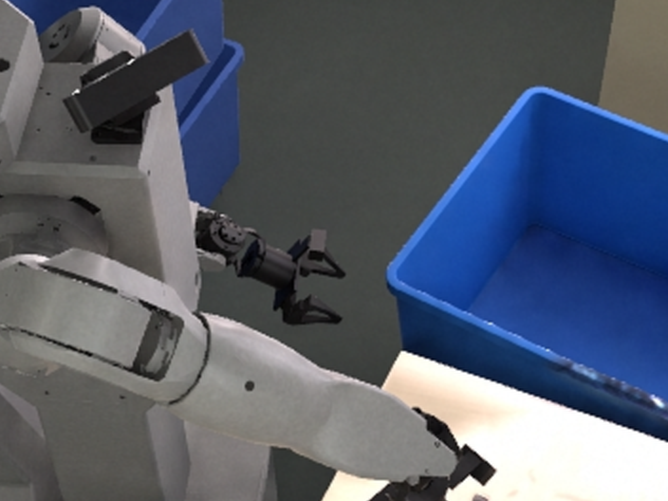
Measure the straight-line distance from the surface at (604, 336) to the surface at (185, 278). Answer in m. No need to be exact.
0.9 metres

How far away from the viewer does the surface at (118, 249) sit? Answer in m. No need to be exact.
2.0 metres

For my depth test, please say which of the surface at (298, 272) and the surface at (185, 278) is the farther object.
The surface at (298, 272)

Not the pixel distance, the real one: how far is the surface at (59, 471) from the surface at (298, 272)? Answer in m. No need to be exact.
0.5 metres

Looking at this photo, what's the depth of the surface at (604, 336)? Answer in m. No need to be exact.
2.7 metres

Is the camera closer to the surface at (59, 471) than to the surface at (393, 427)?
No

